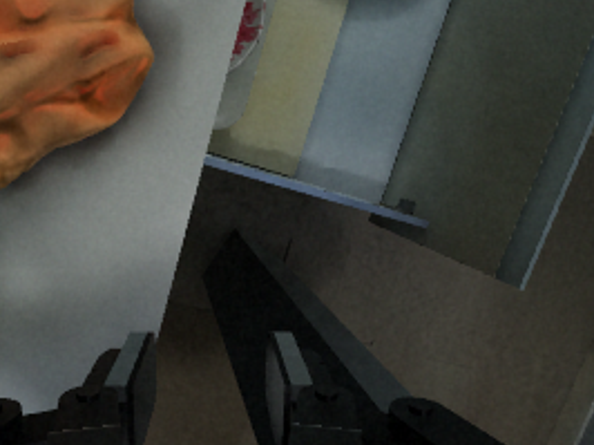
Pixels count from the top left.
Operator: How far does the orange cloth located at 36,50 lie from the point of view of this shot (mm)? Reply in plain English.
Robot: Roughly 313 millimeters from the viewpoint.
Operator: Tell me if point 10,23 is nearer to the camera than 140 millimeters. Return a boolean.
Robot: false
Operator: How far away does point 21,68 sit from the point where this was shot (mm)? Reply in plain English.
Robot: Its depth is about 307 millimeters.
Operator: I'd like the distance from the camera to point 150,273. Answer in mm. Reply in plain English.
Robot: Maybe 384 millimeters.
Operator: Find the distance between point 186,267 and the camera. Answer in mm. Reply in plain English.
Robot: The camera is 1279 millimeters from point 186,267.
